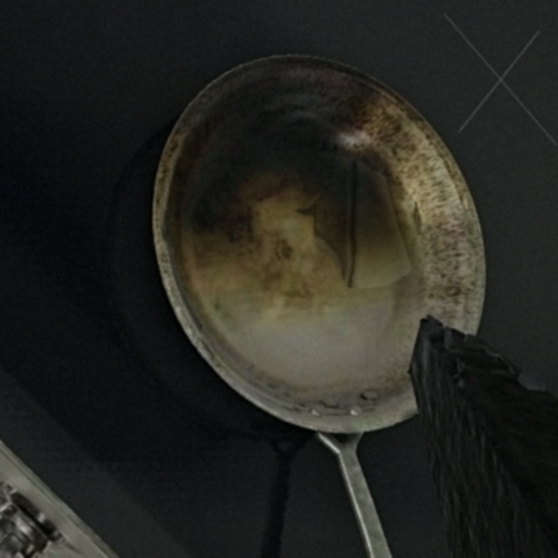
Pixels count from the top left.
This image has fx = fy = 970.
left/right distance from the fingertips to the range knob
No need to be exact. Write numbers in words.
left: six centimetres
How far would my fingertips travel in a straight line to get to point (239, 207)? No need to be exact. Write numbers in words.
forty-three centimetres
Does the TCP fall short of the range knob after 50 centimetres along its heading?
no
